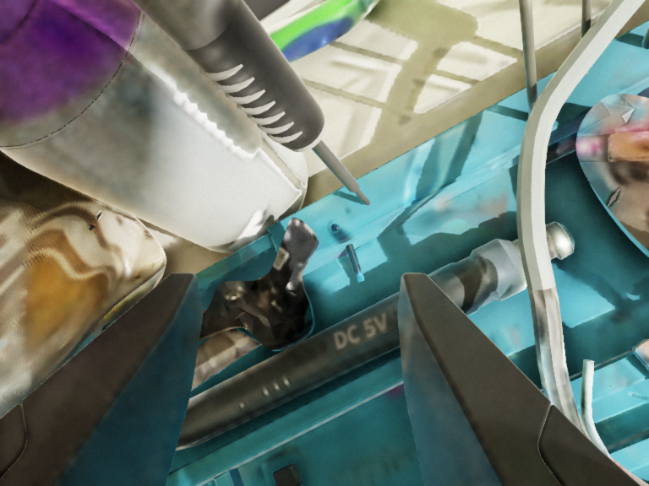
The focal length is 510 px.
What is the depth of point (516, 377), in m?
0.064
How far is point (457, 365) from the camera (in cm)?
6.6
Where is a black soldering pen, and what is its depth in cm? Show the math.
Pixel: (201, 425)
Opposite edges: (278, 353), (299, 395)
Apparent span = sqrt((299 - 278)^2 + (395 - 353)^2) = 47 px
Real span ≈ 1.2 cm
Distance from the camera = focal length * real span / apparent span = 510 * 1.2 / 47 = 13.0 cm
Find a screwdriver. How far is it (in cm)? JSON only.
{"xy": [226, 54], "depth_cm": 7.6}
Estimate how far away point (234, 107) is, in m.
0.110
